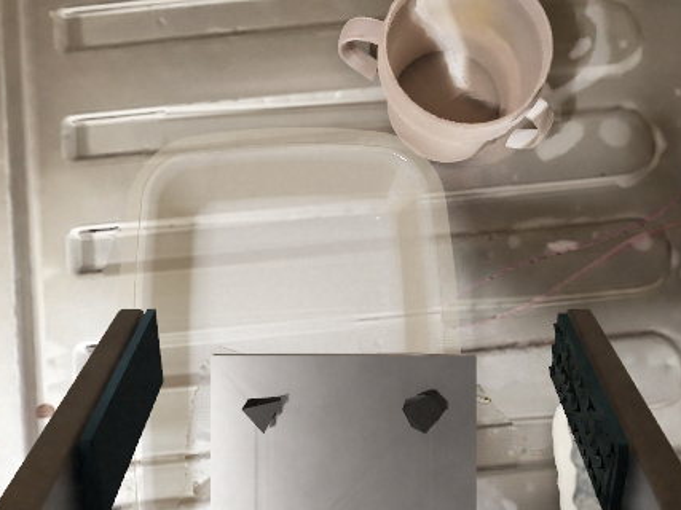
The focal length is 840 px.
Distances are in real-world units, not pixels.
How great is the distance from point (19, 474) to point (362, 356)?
8.7 centimetres

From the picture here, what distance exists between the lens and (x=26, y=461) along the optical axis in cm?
14.9

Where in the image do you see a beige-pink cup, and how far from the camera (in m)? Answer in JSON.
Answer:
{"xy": [452, 91], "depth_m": 0.477}

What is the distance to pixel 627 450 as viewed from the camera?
0.498 ft

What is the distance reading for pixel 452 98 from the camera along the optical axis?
47.7cm

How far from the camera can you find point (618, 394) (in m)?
0.17

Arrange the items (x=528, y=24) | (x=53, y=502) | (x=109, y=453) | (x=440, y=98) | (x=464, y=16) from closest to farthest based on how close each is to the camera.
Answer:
(x=53, y=502), (x=109, y=453), (x=528, y=24), (x=464, y=16), (x=440, y=98)

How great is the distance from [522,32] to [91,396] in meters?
0.32

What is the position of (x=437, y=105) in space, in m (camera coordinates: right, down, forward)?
(0.055, -0.084, 0.476)

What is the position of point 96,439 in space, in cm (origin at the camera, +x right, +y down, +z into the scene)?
(-4.5, 3.4, 15.7)

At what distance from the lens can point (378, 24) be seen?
1.333 ft

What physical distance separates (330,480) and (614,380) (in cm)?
10.2

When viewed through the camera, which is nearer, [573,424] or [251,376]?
[251,376]

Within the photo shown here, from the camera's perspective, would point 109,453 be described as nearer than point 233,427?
No

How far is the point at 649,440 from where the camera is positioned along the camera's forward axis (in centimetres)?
15.1

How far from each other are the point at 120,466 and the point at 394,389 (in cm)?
10.4

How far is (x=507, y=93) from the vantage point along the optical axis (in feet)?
1.50

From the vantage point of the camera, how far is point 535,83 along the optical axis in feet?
1.35
